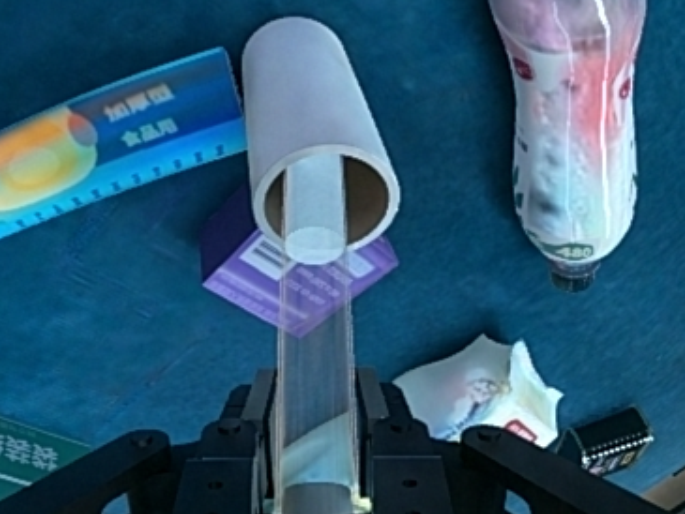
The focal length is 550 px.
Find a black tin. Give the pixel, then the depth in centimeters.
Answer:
(616, 443), 52.0 centimeters

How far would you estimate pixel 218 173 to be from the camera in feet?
0.861

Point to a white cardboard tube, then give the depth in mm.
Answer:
(297, 111), 164 mm

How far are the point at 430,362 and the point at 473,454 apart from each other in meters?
0.309

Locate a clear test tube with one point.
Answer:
[303,454]

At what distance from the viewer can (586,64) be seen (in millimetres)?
198

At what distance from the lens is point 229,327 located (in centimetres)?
33.1

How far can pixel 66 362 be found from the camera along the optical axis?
316 mm

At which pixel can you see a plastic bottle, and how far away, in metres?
[565,44], 0.193 metres

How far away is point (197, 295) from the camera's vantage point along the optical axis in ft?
1.012

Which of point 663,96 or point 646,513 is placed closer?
point 646,513

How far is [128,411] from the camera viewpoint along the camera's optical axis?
1.182ft

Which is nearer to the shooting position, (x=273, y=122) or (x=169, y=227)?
(x=273, y=122)

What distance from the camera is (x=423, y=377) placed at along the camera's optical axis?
38.8cm

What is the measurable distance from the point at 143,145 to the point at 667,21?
0.931 ft

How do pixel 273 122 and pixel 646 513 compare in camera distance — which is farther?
pixel 273 122

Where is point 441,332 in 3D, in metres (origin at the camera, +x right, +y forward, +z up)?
(0.072, 0.385, -0.054)

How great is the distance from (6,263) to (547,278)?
34.9 cm

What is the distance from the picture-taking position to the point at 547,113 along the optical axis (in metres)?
0.227

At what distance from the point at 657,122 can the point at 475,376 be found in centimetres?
20.9

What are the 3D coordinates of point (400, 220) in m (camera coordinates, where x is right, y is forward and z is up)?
(0.033, 0.309, 0.021)
